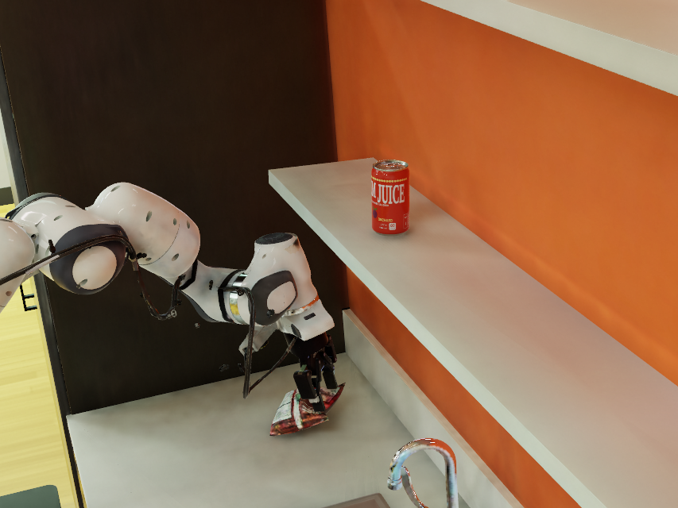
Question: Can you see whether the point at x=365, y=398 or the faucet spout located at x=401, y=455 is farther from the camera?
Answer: The point at x=365, y=398.

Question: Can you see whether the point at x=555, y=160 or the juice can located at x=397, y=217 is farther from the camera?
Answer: The juice can located at x=397, y=217.

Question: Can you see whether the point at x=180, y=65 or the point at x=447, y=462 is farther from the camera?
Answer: The point at x=180, y=65.

